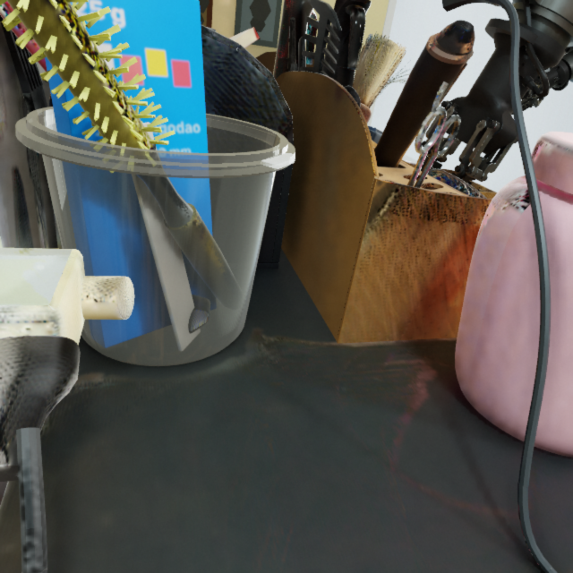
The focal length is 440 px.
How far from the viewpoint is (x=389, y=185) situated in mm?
266

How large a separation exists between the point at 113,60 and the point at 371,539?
0.871 ft

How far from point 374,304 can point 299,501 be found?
148 millimetres

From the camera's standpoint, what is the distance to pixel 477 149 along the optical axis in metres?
0.442

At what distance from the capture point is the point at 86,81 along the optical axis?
182 mm

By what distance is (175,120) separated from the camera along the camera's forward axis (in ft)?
0.881

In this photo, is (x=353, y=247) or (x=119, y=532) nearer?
(x=119, y=532)

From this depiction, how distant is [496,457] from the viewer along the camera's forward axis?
0.242 metres

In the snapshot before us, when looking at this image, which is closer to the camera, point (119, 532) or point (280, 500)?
point (119, 532)

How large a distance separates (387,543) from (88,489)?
0.431 feet

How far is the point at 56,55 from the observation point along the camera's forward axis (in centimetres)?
17.3

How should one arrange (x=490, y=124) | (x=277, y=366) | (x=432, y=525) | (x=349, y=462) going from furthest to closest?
(x=490, y=124)
(x=277, y=366)
(x=349, y=462)
(x=432, y=525)

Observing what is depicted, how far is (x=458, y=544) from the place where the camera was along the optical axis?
0.636ft

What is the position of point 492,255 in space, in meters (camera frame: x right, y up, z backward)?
(0.108, 0.016, -0.232)

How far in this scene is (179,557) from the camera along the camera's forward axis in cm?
17.3

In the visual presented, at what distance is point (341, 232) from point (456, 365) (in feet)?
0.380

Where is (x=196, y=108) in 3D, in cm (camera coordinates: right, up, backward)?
(-5.6, 11.1, -27.7)
